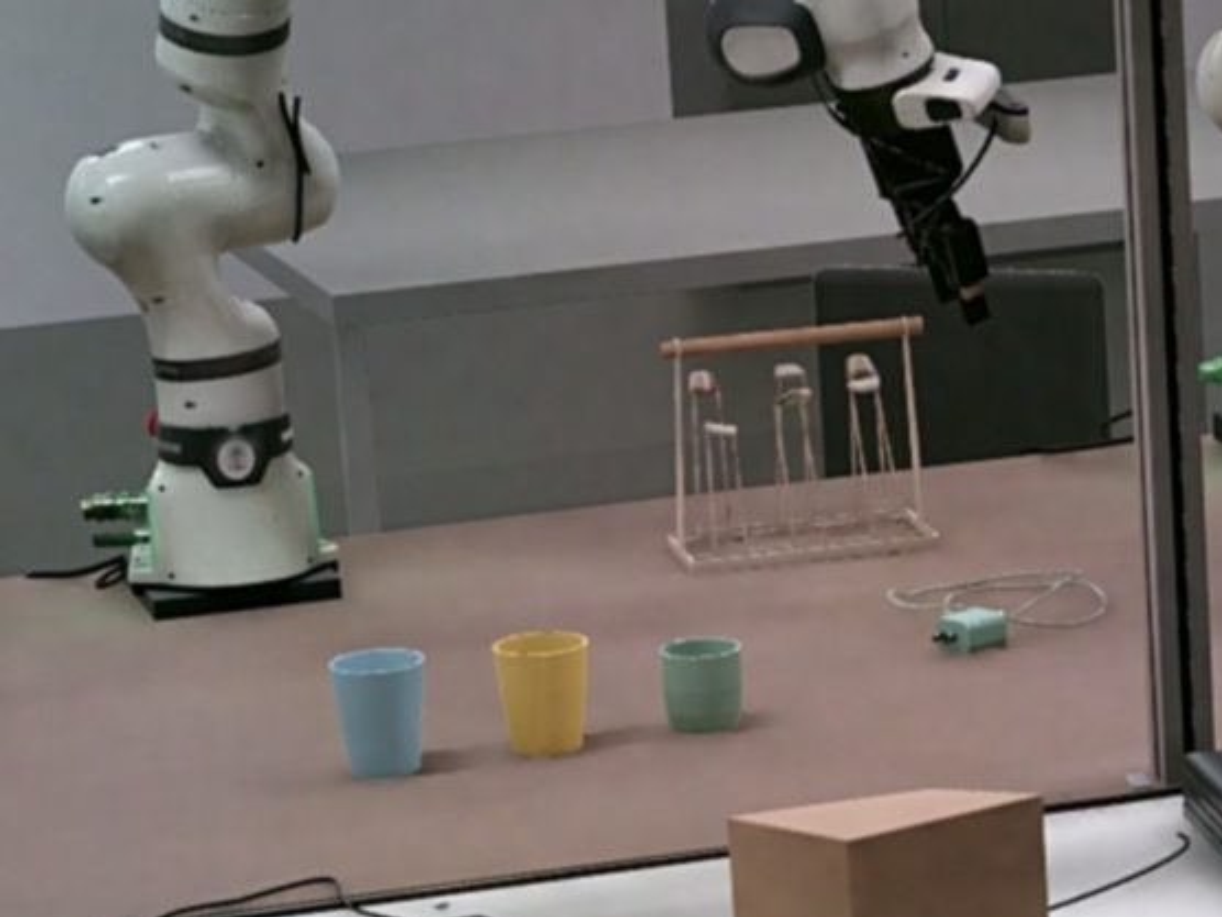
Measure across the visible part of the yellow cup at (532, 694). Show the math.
True size ≈ 6.4 cm
Edges: (501, 694), (584, 694)
Apparent size = 584 − 501 = 83 px
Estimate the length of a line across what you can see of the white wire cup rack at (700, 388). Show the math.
True size ≈ 20.6 cm
Edges: (785, 330), (808, 560)
Apparent size = √((808 − 785)² + (560 − 330)²) = 231 px
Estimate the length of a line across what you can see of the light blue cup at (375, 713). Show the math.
True size ≈ 6.5 cm
Edges: (338, 713), (424, 713)
Apparent size = 424 − 338 = 86 px
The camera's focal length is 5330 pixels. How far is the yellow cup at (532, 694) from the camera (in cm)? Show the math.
Depth = focal length × true size ÷ apparent size = 5330 × 6.4 ÷ 83 = 411.0 cm
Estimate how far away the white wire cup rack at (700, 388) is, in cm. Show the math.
Depth = focal length × true size ÷ apparent size = 5330 × 20.6 ÷ 231 = 475.3 cm
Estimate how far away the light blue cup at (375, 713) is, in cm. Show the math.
Depth = focal length × true size ÷ apparent size = 5330 × 6.5 ÷ 86 = 402.8 cm
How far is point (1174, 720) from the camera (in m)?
3.898
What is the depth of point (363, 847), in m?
3.874
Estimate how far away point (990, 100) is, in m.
4.367
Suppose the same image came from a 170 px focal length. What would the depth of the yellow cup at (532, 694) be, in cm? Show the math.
Depth = focal length × true size ÷ apparent size = 170 × 6.4 ÷ 83 = 13.1 cm
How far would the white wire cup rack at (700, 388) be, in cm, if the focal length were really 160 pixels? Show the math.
Depth = focal length × true size ÷ apparent size = 160 × 20.6 ÷ 231 = 14.3 cm
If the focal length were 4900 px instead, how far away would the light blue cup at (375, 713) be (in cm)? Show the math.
Depth = focal length × true size ÷ apparent size = 4900 × 6.5 ÷ 86 = 370.3 cm
